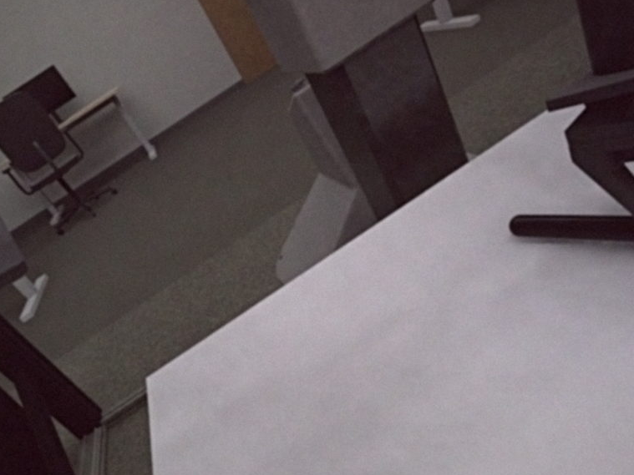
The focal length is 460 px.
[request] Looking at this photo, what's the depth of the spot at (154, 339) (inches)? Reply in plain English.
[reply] Looks like 67.4 inches.
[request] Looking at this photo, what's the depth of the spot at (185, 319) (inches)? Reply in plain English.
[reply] Looks like 68.0 inches.
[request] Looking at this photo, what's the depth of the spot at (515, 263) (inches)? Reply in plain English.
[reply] Looks like 12.9 inches.
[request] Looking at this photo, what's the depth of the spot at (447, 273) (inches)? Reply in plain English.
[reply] Looks like 13.7 inches.
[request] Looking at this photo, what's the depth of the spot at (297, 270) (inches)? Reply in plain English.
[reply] Looks like 36.3 inches.
